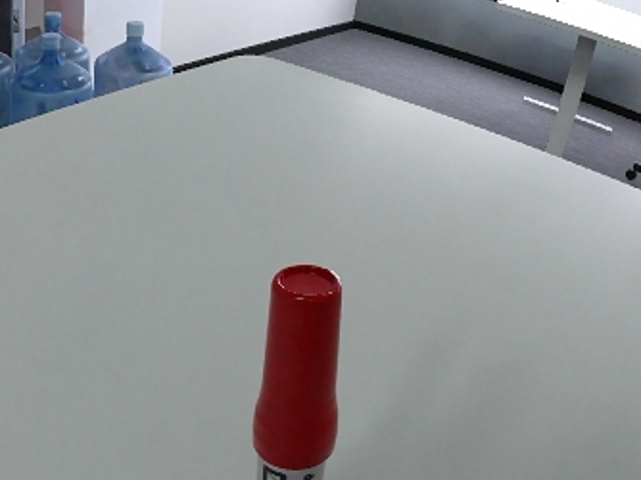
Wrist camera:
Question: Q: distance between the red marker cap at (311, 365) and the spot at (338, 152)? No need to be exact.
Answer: 42 cm

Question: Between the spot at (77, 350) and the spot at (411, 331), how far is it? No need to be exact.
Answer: 18 cm

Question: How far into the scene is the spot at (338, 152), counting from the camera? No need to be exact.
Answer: 49 cm

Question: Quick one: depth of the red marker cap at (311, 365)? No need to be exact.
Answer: 8 cm

